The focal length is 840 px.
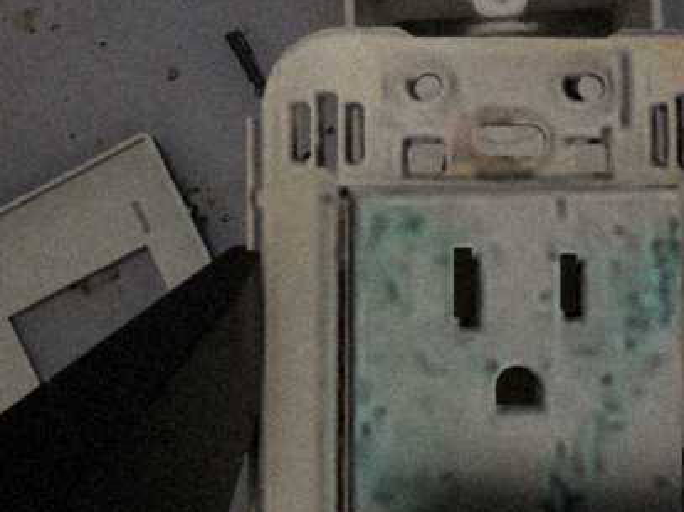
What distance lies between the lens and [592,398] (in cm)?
9.8

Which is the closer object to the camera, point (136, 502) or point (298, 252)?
point (136, 502)

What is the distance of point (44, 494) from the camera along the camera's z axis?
0.212ft

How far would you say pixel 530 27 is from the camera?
0.194m

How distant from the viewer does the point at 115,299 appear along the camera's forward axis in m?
0.220

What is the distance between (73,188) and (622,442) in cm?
15.8

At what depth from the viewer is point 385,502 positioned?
0.100 meters

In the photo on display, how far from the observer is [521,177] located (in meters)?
0.102

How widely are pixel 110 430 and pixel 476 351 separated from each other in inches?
1.73

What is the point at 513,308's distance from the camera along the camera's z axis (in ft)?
0.321

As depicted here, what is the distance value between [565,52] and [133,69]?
143 mm

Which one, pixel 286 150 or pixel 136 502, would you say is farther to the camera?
pixel 286 150

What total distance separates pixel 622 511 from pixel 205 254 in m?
0.129

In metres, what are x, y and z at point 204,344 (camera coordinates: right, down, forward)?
(-0.013, 0.009, 0.086)

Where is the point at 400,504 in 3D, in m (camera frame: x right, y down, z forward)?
(0.007, 0.029, 0.100)

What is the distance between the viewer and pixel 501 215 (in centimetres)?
9.7

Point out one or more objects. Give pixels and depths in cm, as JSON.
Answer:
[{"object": "white cover plate", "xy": [94, 197], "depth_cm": 21.5}]
